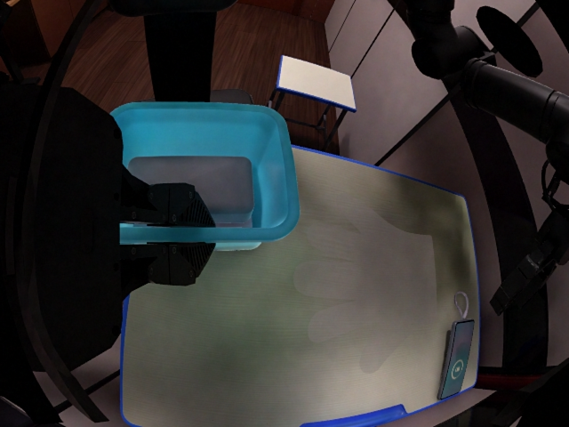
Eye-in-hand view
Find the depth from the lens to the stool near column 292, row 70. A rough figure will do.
about 0.90 metres

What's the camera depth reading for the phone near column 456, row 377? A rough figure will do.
about 0.31 metres

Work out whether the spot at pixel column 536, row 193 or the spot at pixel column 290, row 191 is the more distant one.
the spot at pixel column 536, row 193

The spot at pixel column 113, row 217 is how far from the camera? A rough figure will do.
about 0.07 metres

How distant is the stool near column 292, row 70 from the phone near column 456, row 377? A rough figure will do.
about 1.12 metres

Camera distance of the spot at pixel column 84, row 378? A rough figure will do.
about 0.26 metres

